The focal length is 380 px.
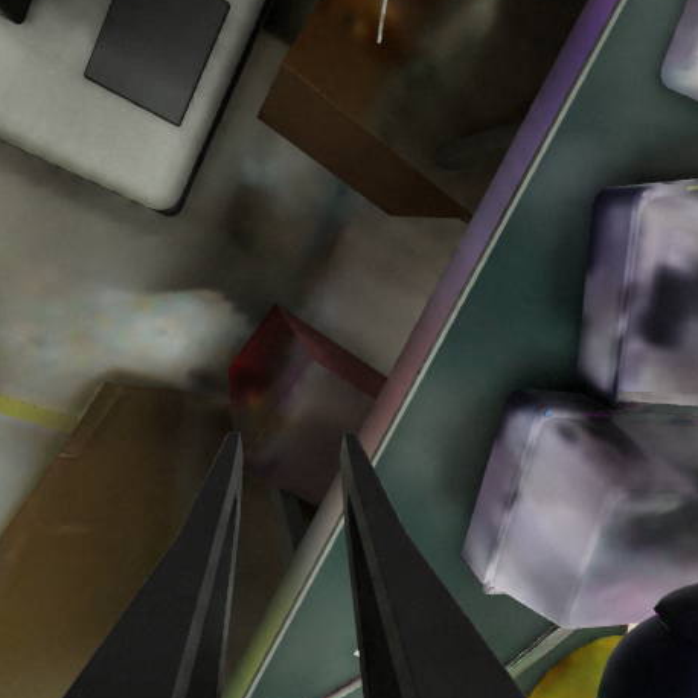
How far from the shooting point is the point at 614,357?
8.33 inches

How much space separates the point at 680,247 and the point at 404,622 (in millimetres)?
187

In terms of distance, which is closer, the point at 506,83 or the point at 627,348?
the point at 627,348

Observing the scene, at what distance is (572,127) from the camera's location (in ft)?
0.593

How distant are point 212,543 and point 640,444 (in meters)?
0.212

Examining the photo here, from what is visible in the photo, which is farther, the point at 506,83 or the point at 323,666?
the point at 506,83

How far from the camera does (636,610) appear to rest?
224 mm

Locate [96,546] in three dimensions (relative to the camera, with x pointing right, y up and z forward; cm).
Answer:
(-31.5, -22.6, 45.3)

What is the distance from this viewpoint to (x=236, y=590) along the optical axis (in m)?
0.504

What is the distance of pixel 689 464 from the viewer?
0.717 feet

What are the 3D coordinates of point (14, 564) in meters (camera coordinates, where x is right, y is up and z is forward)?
(-0.380, -0.229, 0.403)

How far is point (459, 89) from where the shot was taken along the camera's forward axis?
535 mm

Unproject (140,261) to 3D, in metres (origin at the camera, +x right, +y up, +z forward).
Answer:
(-0.466, 0.203, 0.732)

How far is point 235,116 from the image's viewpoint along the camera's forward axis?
0.695 meters

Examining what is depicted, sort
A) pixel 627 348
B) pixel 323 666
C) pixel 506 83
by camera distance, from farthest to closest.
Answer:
pixel 506 83, pixel 323 666, pixel 627 348

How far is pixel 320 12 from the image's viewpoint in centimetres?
43.1

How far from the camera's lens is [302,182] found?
31.28 inches

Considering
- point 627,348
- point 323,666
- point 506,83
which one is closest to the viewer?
point 627,348

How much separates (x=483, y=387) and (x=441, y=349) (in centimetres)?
3.5

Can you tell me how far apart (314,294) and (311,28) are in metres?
0.547

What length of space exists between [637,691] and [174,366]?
87.2 centimetres

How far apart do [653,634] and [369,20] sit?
24.30 inches
